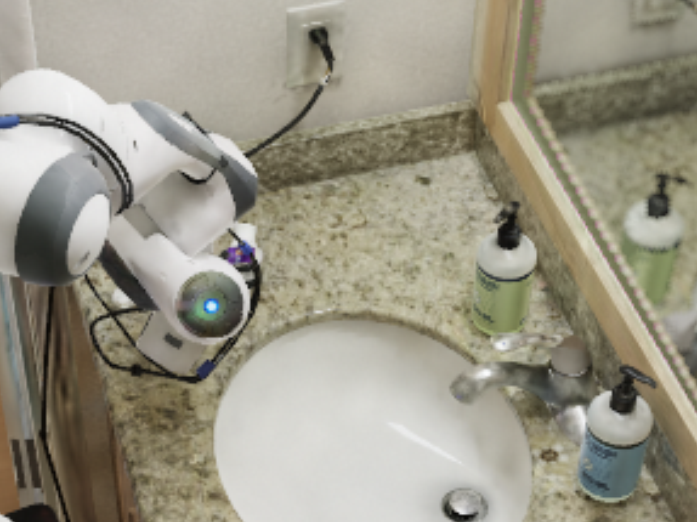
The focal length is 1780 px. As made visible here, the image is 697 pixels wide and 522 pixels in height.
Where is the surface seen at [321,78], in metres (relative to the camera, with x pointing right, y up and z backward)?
(-0.032, 0.214, -2.120)

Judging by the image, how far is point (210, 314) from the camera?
1.751 m

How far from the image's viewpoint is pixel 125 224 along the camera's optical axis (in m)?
1.772

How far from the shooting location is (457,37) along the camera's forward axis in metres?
2.246

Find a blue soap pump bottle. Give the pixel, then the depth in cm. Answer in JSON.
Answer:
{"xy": [601, 464], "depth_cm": 189.7}

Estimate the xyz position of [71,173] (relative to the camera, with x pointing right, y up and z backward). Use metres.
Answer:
(-0.216, 0.069, -1.387)

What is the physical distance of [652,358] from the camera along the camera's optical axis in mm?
1910

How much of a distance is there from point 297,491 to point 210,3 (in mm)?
584

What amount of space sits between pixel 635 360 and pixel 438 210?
0.423m

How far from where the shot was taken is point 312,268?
2198 millimetres

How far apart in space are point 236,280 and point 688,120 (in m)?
0.463

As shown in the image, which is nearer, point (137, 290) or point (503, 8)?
point (137, 290)

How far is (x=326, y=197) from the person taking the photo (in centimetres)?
229.1

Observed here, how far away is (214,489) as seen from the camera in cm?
194.4

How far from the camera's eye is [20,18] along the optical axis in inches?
79.31

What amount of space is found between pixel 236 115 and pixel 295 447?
0.421m
